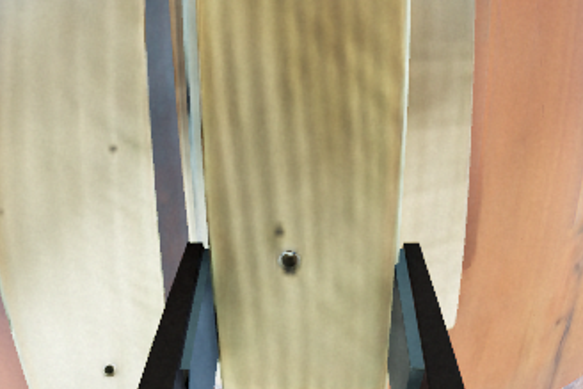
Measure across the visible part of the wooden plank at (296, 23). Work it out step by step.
Actual size ~ 4.6 cm
Opposite edges: (195, 23), (410, 23)
Size in the image = 410 - 195 = 215 px
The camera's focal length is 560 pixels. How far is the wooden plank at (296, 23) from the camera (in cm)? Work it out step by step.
Depth = focal length * actual size / size in the image = 560 * 4.6 / 215 = 12.0 cm
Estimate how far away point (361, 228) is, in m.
0.132
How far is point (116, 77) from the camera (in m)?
0.145
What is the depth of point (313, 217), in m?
0.131
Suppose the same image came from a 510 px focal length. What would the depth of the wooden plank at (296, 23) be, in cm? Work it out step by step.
Depth = focal length * actual size / size in the image = 510 * 4.6 / 215 = 10.9 cm
